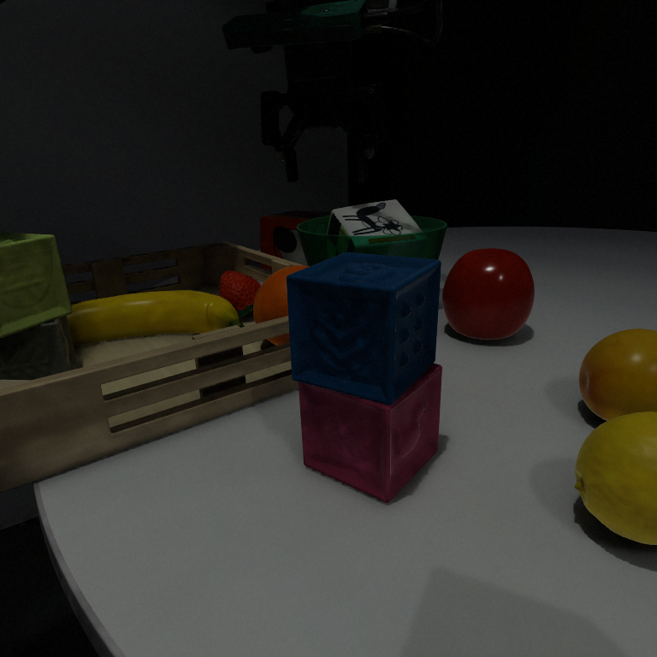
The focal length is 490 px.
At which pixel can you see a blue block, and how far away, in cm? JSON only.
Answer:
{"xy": [355, 351], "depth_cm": 21.5}

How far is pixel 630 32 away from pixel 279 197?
35.35 inches

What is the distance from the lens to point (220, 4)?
46.98 inches

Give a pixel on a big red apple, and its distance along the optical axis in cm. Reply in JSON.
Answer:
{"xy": [498, 281], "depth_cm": 38.8}

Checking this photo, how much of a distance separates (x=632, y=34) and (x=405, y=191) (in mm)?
730

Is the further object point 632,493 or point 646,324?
point 646,324

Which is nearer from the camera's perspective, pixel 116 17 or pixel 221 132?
pixel 116 17

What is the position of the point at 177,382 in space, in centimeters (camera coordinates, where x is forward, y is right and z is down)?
(28.9, -8.9, 3.2)

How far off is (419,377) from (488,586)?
0.308 feet

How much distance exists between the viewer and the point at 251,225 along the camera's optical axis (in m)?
1.40

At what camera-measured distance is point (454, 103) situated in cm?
134.9

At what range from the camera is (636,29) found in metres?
0.95

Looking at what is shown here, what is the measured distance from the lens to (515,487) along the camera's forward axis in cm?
24.2

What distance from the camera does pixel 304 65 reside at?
0.51 meters

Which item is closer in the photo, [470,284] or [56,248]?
[56,248]

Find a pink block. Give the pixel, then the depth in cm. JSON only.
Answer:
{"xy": [380, 460], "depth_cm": 23.0}

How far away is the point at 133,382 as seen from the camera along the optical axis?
35.2cm

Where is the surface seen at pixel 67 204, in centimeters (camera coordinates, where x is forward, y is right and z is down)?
(111.8, -59.9, -28.5)

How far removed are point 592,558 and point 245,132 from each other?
1322 mm

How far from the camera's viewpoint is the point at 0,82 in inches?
39.00
